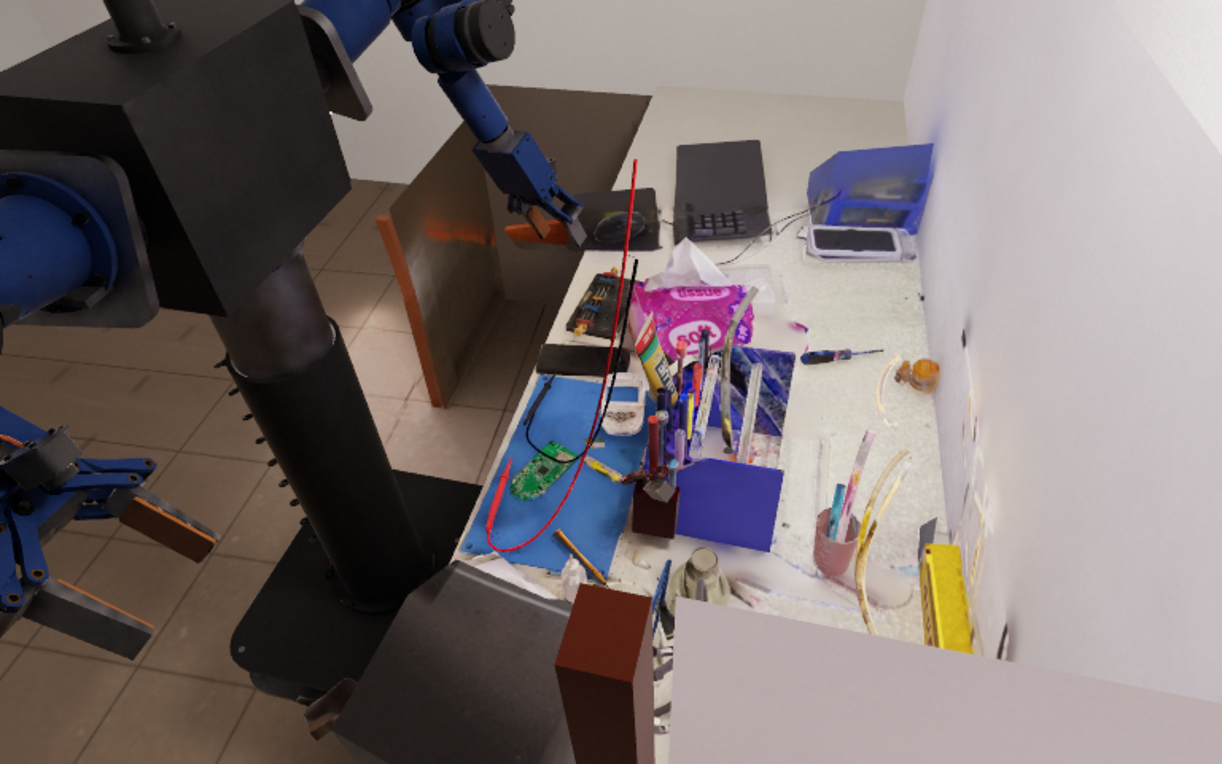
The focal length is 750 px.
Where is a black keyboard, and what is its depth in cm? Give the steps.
Pixel: (729, 174)
Opposite edges: (674, 197), (766, 190)
Span in the image = √((766 − 674)² + (197 − 190)²) = 92 px
Actual span ≈ 19.7 cm
Depth = focal length × actual span ÷ span in the image = 750 × 19.7 ÷ 92 = 160.6 cm
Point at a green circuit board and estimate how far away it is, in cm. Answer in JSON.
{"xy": [541, 465], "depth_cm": 108.8}
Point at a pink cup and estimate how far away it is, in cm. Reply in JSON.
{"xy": [834, 557], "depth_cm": 91.6}
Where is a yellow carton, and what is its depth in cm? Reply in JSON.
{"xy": [937, 592], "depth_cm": 88.6}
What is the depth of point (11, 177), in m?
0.647
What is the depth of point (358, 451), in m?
1.173
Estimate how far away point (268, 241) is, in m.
0.878
